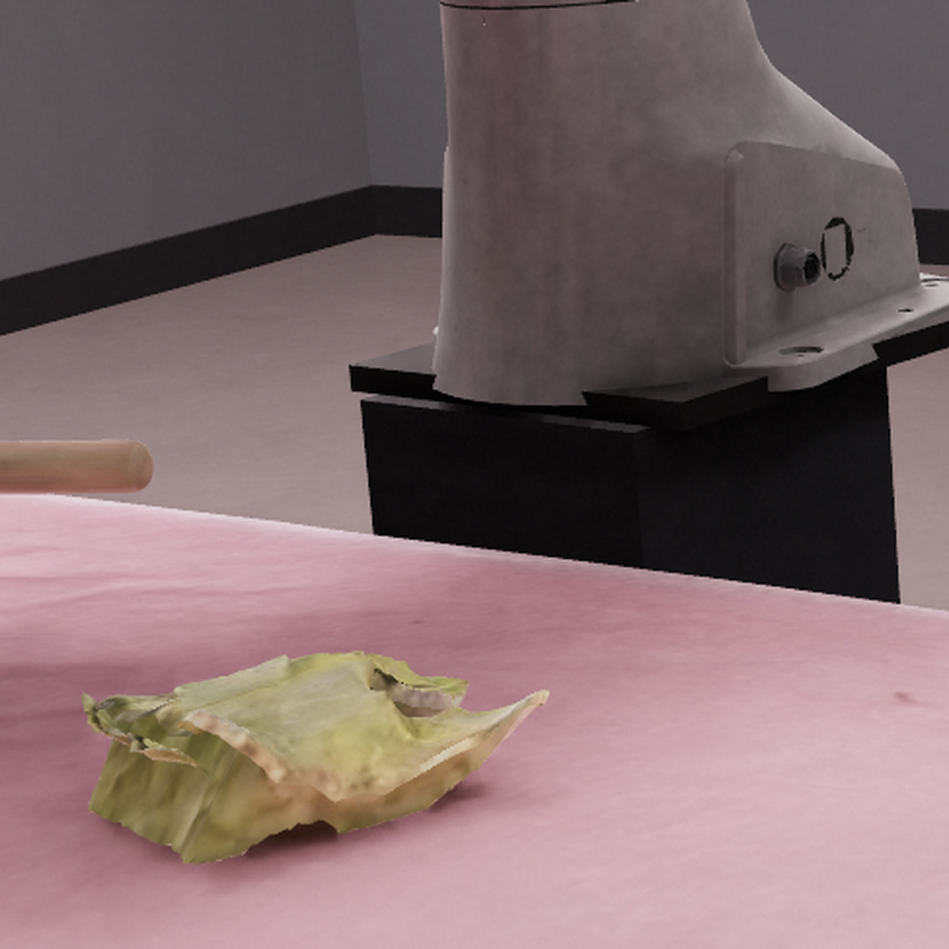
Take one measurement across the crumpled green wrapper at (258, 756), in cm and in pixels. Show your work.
Physical size ≈ 11.7 cm
Endpoints: (95, 788), (545, 700)
Apparent size = √((545 − 95)² + (788 − 700)²) = 459 px
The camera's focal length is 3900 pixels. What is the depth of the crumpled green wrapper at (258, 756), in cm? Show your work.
Depth = focal length × physical size / apparent size = 3900 × 11.7 / 459 = 99.4 cm
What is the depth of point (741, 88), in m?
1.404
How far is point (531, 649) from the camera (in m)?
1.098
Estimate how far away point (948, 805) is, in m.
0.932
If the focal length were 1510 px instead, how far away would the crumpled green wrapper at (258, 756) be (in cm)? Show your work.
Depth = focal length × physical size / apparent size = 1510 × 11.7 / 459 = 38.5 cm
